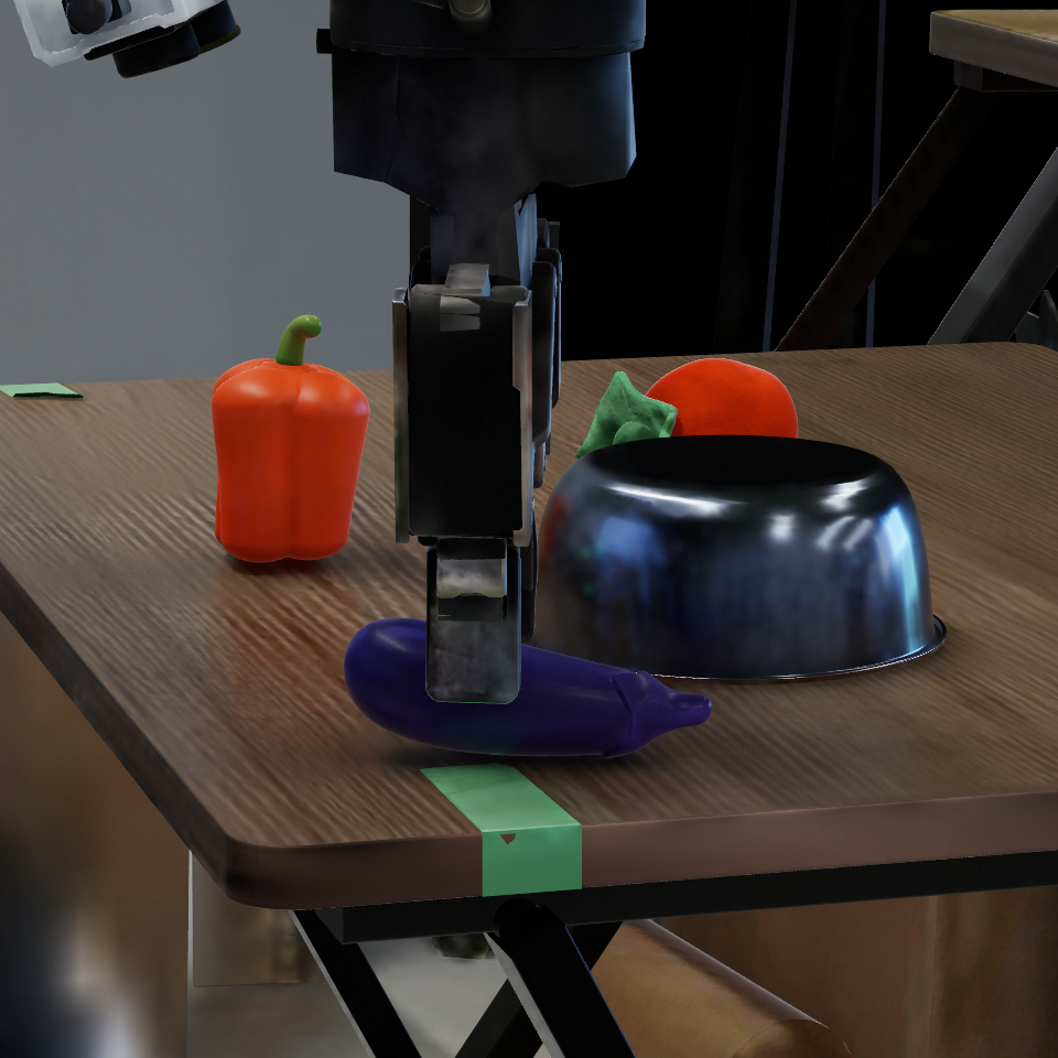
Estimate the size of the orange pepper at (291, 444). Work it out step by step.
Actual span ≈ 6.8 cm
Endpoints: (288, 326), (294, 558)
Span in the image = √((294 - 288)² + (558 - 326)²) = 232 px
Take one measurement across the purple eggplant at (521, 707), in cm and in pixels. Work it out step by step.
Actual span ≈ 2.7 cm
Endpoints: (511, 755), (536, 646)
Span in the image = √((536 - 511)² + (755 - 646)²) = 112 px
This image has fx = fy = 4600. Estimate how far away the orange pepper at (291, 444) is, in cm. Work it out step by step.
Depth = focal length × actual span / span in the image = 4600 × 6.8 / 232 = 134.8 cm
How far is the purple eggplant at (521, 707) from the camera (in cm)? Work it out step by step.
Depth = focal length × actual span / span in the image = 4600 × 2.7 / 112 = 110.9 cm
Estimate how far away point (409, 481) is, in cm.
105.3
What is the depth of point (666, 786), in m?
1.104
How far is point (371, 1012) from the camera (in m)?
1.700
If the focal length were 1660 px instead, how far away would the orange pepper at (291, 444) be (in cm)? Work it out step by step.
Depth = focal length × actual span / span in the image = 1660 × 6.8 / 232 = 48.7 cm
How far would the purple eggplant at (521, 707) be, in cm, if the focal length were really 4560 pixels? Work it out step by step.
Depth = focal length × actual span / span in the image = 4560 × 2.7 / 112 = 109.9 cm
